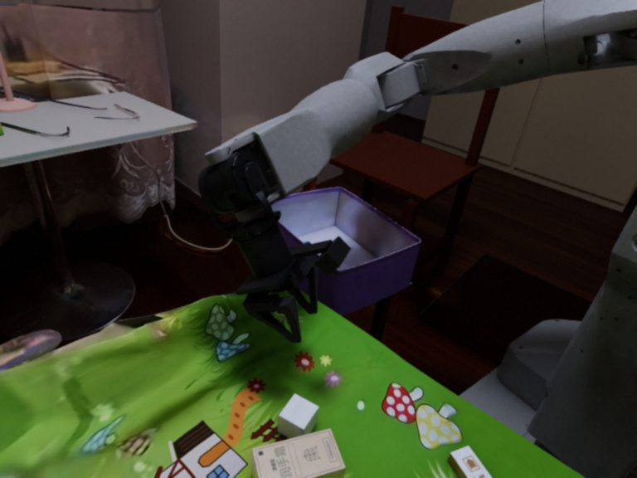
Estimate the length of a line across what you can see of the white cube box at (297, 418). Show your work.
Physical size ≈ 5.2 cm
Opposite edges: (287, 437), (308, 400)
Size in pixels = √((308 − 287)² + (437 − 400)²) = 43 px
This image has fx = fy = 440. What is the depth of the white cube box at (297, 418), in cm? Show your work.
Depth = focal length × physical size ÷ size in pixels = 440 × 5.2 ÷ 43 = 53.2 cm
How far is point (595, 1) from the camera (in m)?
0.620
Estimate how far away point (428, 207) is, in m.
2.473
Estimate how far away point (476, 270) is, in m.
1.941
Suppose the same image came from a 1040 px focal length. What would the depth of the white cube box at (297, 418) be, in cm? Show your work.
Depth = focal length × physical size ÷ size in pixels = 1040 × 5.2 ÷ 43 = 125.8 cm
